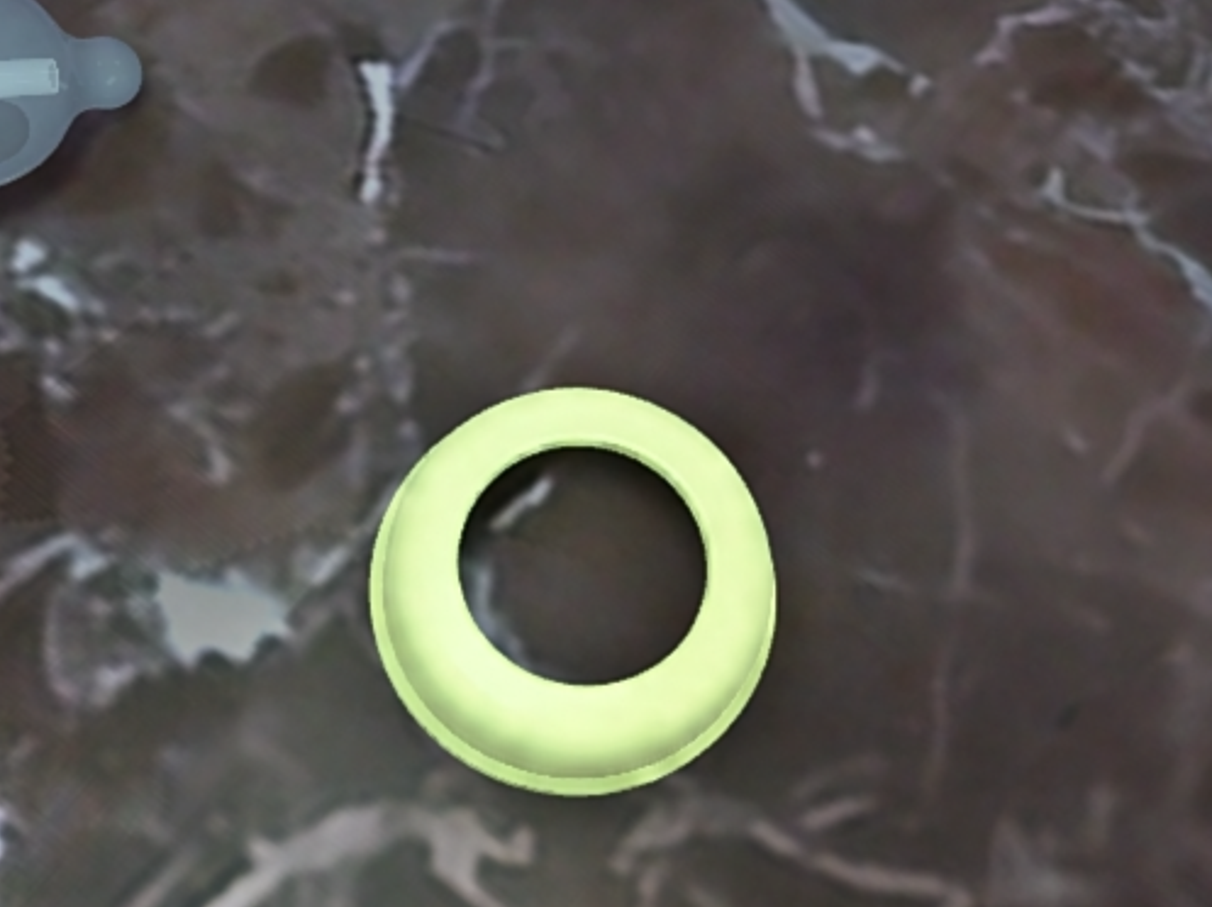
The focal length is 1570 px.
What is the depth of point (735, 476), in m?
0.240
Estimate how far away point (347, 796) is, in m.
0.240
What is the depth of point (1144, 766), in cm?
24.7
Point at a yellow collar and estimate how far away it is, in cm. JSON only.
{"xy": [413, 632], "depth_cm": 23.0}
